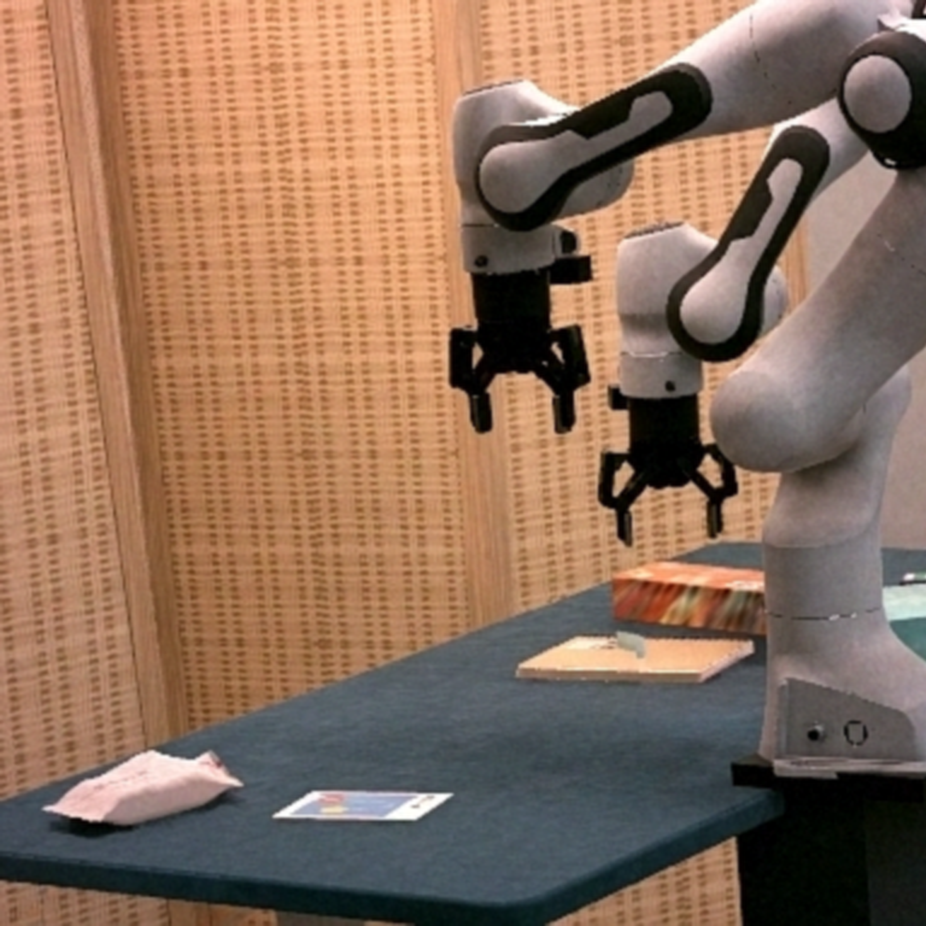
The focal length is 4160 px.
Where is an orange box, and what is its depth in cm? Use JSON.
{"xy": [722, 601], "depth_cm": 456.3}
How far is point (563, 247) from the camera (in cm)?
402.9
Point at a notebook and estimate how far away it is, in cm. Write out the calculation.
Pixel: (686, 652)
Endpoints: (535, 656), (739, 660)
Size in pixels = √((739 - 535)² + (660 - 656)²) = 204 px
Physical size ≈ 22.1 cm
Depth = focal length × physical size / size in pixels = 4160 × 22.1 / 204 = 450.7 cm
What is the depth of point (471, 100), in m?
3.953
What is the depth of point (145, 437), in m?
5.433
